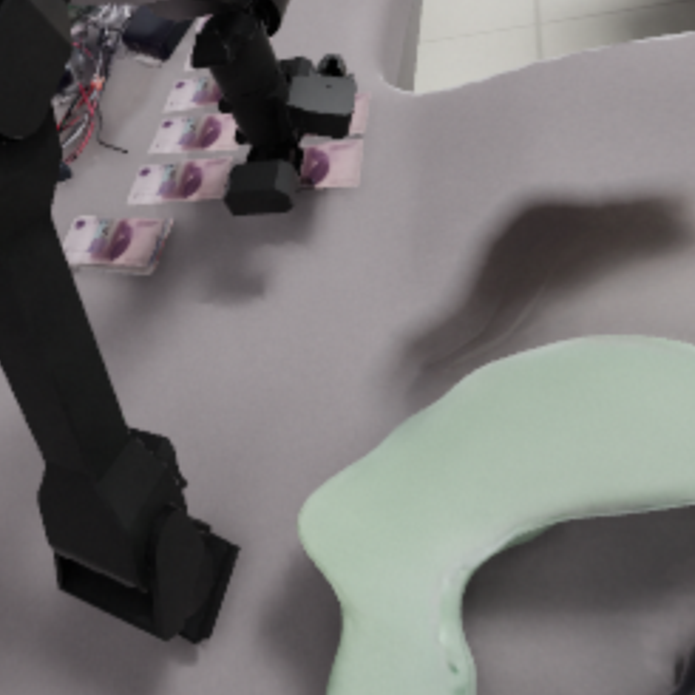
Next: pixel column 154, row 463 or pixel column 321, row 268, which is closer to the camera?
pixel column 154, row 463
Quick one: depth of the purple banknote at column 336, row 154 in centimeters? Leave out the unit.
57.9
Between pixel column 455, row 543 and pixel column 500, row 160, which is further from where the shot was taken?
pixel column 500, row 160
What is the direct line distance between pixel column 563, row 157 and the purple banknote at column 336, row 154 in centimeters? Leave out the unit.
21.2
